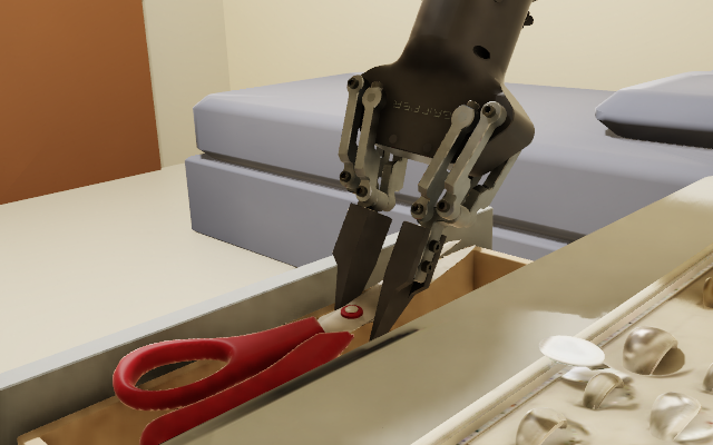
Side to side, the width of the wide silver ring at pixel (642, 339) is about 1.2 cm.
